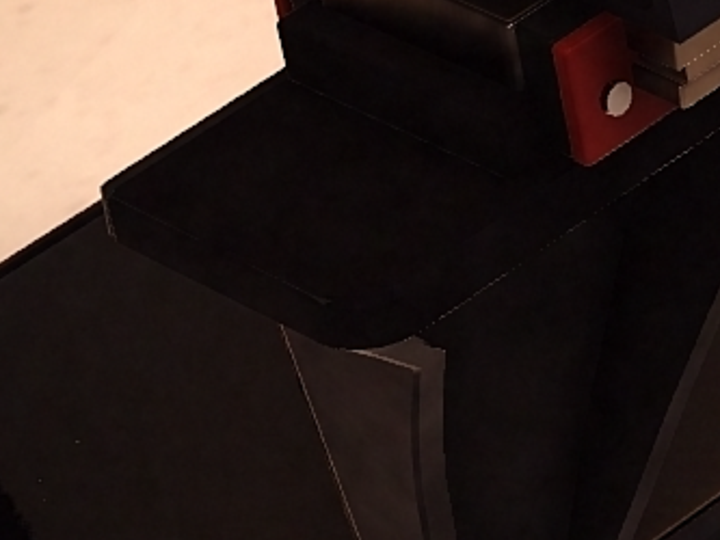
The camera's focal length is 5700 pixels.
The picture puts the spot at (208, 439) at a depth of 499 millimeters.
The picture puts the spot at (44, 452) at a depth of 501 millimeters.
The picture puts the spot at (44, 184) at a depth of 577 millimeters.
The picture puts the spot at (72, 405) at a depth of 506 millimeters.
The picture puts the spot at (463, 245) at a depth of 386 millimeters.
The picture puts the spot at (593, 262) at a depth of 440 millimeters.
The range from the camera to the spot at (621, 435) is 446 millimeters.
Between the spot at (463, 245) and the spot at (44, 184), the distance is 196 millimeters.
